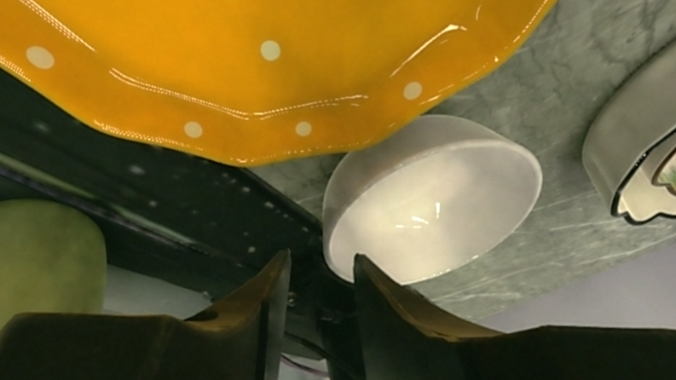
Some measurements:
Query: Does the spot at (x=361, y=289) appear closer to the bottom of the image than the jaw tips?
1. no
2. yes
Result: 2.
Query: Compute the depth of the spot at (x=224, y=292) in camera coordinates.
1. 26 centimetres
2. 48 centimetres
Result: 1.
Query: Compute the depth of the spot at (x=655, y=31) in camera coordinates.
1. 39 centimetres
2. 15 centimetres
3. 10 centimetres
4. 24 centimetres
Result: 2.
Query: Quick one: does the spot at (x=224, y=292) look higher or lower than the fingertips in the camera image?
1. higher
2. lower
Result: 2.
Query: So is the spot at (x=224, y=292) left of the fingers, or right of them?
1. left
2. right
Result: 1.
